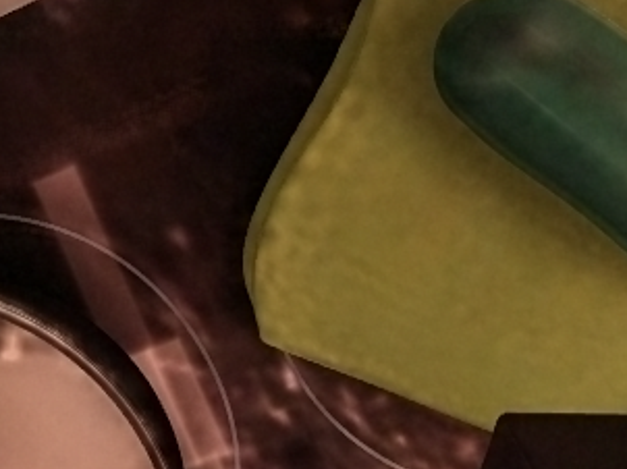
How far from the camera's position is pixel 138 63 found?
0.155m

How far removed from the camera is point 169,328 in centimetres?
16.6

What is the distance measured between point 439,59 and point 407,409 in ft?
0.240

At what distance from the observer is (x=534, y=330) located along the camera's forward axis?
0.159 meters

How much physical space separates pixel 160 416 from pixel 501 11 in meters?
0.098

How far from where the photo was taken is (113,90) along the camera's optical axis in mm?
156

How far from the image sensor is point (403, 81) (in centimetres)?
14.8

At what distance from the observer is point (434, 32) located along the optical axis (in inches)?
5.77

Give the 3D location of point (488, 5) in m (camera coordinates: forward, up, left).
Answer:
(0.126, 0.036, -0.027)

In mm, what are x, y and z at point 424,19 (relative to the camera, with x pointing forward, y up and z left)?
(146, 39, -20)

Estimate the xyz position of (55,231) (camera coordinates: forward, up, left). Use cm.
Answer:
(16.2, 0.0, 5.4)

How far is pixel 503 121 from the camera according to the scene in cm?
12.9

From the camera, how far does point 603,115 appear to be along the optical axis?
12.4cm

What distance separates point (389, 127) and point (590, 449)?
10.2cm

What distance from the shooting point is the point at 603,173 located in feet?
0.420
